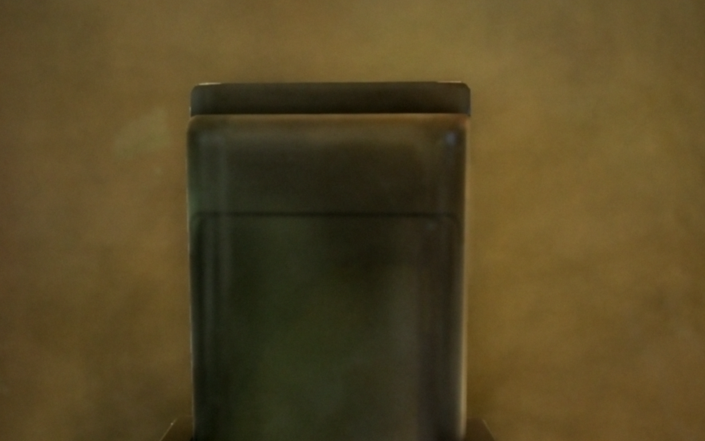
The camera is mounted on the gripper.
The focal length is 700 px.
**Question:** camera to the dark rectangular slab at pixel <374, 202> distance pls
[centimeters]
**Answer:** About 11.7 cm

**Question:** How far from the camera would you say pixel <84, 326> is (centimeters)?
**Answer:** About 18.2 cm

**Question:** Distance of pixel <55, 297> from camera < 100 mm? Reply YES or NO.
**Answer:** NO

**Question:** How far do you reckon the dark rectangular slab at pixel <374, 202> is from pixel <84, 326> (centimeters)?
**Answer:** About 10.3 cm

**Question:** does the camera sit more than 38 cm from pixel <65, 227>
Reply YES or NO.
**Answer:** NO

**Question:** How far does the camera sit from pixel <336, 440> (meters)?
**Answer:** About 0.122 m

